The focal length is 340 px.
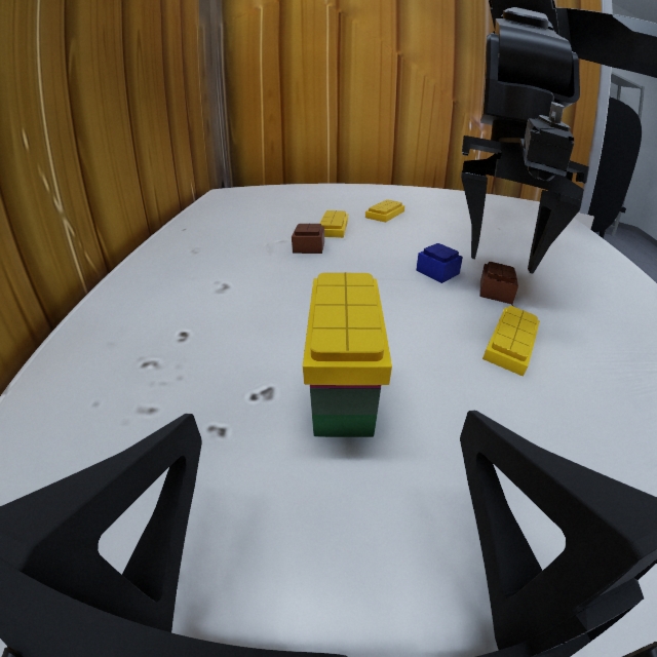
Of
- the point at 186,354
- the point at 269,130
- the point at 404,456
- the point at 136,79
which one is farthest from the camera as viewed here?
the point at 269,130

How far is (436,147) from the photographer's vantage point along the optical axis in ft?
2.025

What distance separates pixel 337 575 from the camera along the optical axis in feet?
0.370

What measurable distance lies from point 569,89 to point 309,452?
0.318 metres

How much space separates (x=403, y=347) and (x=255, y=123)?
628mm

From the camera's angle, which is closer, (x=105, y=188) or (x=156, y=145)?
(x=105, y=188)

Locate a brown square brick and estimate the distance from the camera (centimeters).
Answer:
(497, 288), 26.8 centimeters

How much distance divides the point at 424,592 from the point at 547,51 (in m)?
0.335

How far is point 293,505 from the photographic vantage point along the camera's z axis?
14.0 centimetres

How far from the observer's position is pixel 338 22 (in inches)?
18.54

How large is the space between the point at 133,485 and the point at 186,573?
0.267 ft

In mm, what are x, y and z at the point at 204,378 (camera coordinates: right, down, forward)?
(-80, 32, 205)

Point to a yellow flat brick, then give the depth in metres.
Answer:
[353,349], 0.117 metres

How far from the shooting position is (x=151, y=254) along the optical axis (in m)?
0.371

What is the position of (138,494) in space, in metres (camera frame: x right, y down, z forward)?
(-0.047, 0.041, 0.067)

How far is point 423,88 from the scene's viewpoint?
54.4cm

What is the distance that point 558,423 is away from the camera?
0.546 feet

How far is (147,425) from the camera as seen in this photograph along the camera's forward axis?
173 millimetres

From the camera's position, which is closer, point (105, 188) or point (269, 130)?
point (105, 188)

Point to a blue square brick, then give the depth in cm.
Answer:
(438, 262), 29.0 cm
